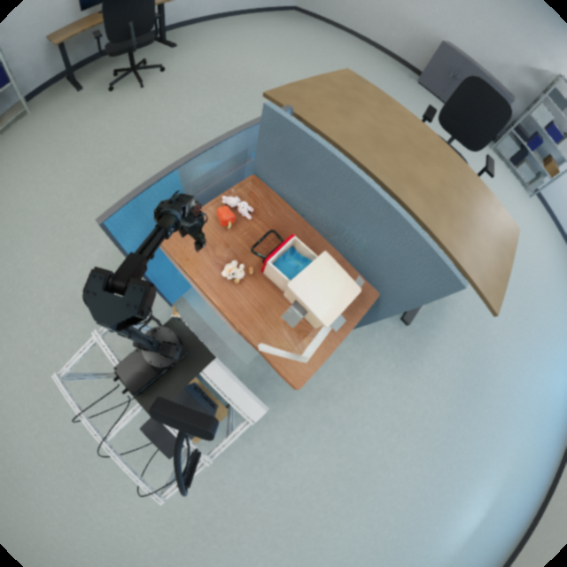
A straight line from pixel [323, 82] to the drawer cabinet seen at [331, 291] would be 122 cm long.
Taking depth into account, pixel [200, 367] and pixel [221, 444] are 23 cm apart.
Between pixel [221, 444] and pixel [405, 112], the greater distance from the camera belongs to pixel [405, 112].
